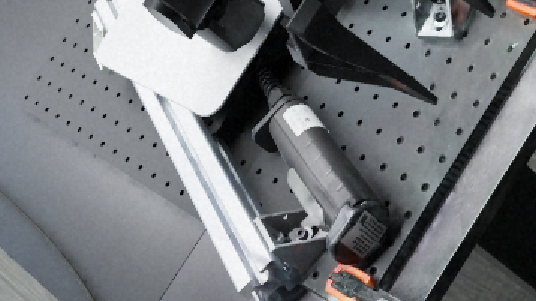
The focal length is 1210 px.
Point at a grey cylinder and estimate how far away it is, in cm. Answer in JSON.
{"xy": [343, 201], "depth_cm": 92.1}
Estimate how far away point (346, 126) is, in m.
1.020
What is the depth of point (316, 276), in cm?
96.9
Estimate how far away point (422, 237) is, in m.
0.931
